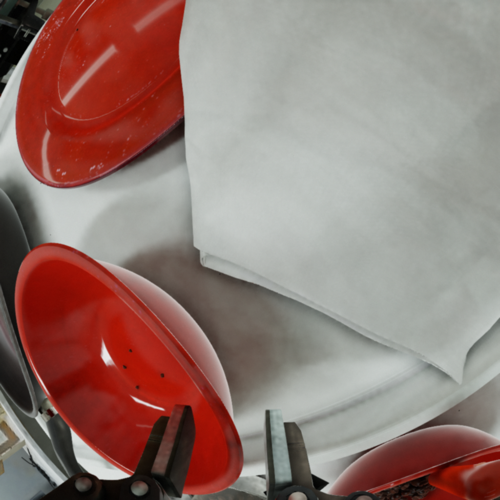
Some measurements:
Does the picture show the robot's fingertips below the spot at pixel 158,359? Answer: Yep.
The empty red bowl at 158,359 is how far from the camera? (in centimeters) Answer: 14.2 centimetres or so.
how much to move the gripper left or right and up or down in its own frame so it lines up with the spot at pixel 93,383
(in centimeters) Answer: Go 11.2 centimetres left and 3.9 centimetres down.
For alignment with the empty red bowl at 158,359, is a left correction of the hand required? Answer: yep
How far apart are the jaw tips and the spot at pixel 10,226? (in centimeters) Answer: Distance is 23.2 centimetres.
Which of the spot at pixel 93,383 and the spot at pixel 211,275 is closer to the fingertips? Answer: Closest is the spot at pixel 211,275.
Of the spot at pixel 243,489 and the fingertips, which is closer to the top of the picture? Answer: The fingertips are closer to the top edge than the spot at pixel 243,489.
